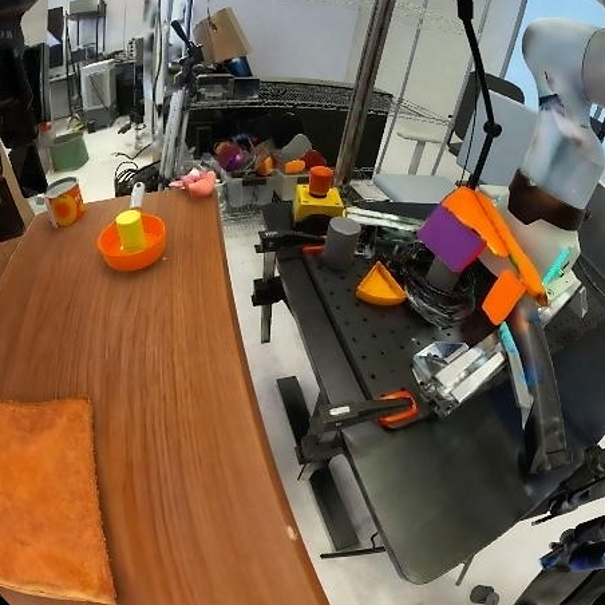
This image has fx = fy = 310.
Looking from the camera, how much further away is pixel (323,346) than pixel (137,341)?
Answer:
That's about 7.9 cm.
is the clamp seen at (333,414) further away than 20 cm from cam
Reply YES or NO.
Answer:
YES
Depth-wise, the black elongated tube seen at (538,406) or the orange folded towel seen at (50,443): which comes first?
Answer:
That would be the orange folded towel.
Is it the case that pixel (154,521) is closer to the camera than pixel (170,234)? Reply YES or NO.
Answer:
YES
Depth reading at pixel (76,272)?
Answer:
32.9 cm from the camera.
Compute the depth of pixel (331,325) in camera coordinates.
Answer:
38.0 cm.
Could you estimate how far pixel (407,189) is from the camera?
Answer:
Around 121.6 cm.
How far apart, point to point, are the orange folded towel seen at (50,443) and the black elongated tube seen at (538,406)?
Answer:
They're about 46.9 cm apart.
